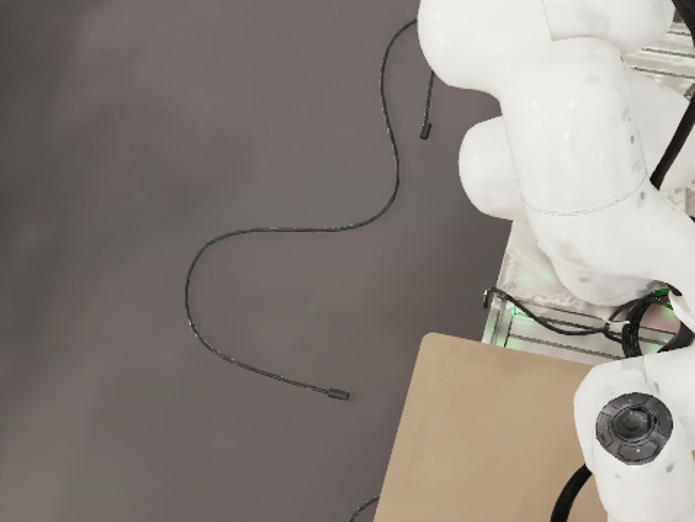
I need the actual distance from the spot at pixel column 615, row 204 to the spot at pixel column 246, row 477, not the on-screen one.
5.3 ft or so.
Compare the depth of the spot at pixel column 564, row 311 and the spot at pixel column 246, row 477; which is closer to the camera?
The spot at pixel column 564, row 311 is in front.
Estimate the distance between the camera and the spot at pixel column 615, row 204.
The camera is 4.4 ft from the spot at pixel column 615, row 204.
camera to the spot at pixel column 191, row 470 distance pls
I'd estimate 9.4 ft.
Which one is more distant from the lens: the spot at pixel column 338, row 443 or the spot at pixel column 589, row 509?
I think the spot at pixel column 338, row 443.
